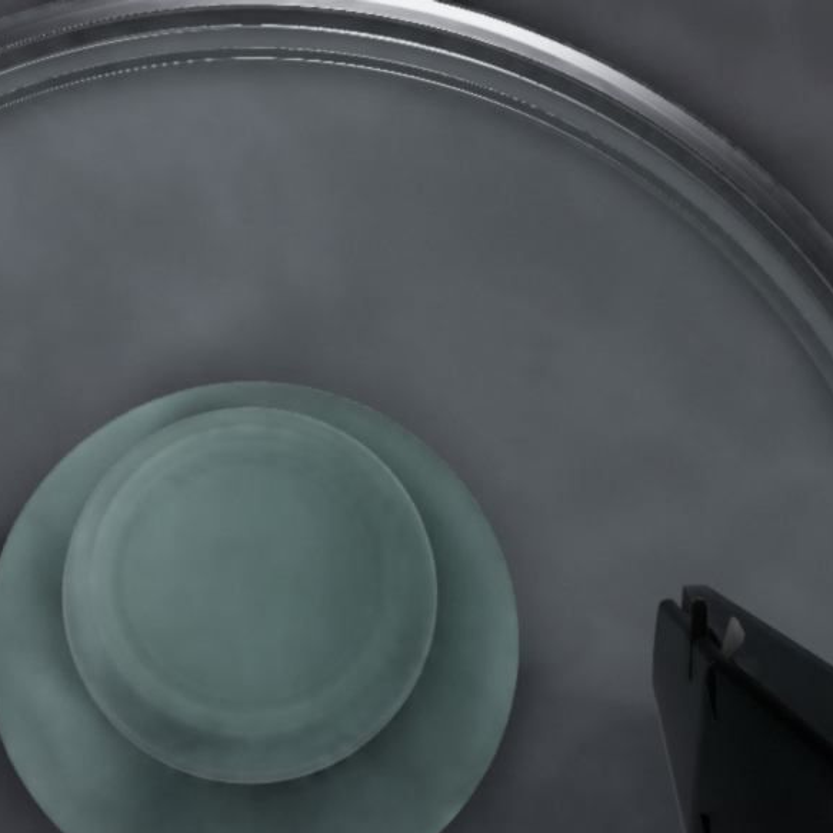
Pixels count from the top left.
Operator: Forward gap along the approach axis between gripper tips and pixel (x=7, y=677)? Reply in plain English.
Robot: Pixel (x=7, y=677) is 1.7 centimeters ahead.
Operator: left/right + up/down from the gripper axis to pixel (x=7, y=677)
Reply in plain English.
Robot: It's 2.3 centimeters left and 1.1 centimeters down in the gripper's frame.
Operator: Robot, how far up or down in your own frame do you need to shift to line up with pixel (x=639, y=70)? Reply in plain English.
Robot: Target offset 2.8 centimeters up.
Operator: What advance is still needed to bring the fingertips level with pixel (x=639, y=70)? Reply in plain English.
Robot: Estimated 8.7 centimeters.
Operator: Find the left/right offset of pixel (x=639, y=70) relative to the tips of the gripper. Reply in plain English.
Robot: It comes to 4.7 centimeters right.
